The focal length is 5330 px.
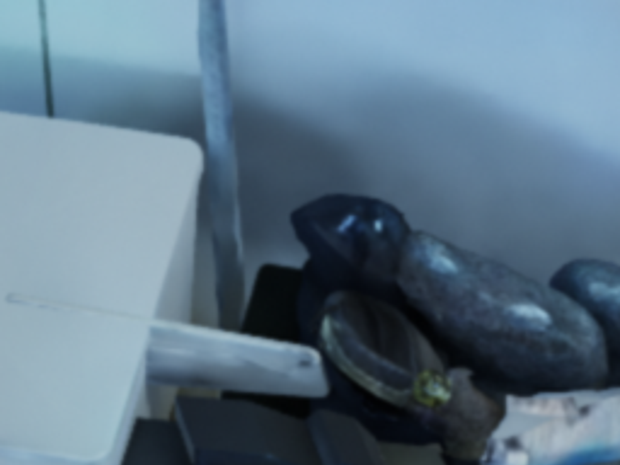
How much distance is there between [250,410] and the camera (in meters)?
4.472

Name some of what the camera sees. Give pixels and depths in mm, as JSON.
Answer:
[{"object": "bag", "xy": [567, 417], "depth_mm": 4456}]

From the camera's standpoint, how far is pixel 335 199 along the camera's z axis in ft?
14.858

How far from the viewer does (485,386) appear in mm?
4556

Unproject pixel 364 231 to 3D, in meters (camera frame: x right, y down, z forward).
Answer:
(0.046, -0.001, 4.502)

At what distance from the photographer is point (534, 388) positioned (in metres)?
4.540

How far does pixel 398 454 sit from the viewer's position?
4493 mm

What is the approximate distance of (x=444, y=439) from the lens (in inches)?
177.53

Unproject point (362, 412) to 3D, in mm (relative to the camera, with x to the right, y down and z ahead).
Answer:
(44, 152, 4508)

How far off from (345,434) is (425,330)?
14.5cm

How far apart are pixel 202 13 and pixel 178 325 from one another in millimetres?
264

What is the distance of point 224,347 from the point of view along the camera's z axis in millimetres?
4501

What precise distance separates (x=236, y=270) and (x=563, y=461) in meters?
0.447

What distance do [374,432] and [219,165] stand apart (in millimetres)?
291

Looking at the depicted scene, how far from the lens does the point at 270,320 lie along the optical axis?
4.672m
